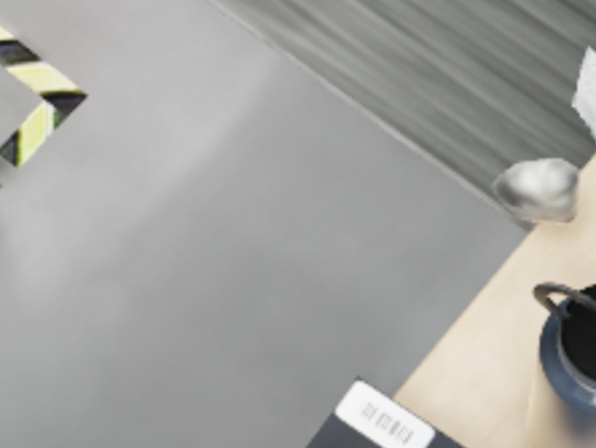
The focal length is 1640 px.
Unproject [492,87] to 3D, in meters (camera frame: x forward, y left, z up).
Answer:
(2.433, -0.288, 0.203)

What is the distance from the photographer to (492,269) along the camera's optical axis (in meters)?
2.313

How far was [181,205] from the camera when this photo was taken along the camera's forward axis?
239.2cm

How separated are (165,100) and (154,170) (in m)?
0.118

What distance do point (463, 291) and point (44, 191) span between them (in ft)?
2.077

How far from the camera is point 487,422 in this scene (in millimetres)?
1161

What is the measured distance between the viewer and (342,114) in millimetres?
2434

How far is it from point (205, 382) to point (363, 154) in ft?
1.354

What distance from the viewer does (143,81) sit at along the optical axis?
248.3 cm

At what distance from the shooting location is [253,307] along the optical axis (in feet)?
7.601

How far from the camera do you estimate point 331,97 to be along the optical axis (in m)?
2.446

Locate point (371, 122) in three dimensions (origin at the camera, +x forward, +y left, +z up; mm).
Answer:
(2424, -109, 151)

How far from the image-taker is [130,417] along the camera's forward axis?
2.263 metres

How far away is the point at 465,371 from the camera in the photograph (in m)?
1.177

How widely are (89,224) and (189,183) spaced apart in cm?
15.7

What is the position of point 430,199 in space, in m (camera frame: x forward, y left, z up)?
(2.365, -0.191, 0.035)
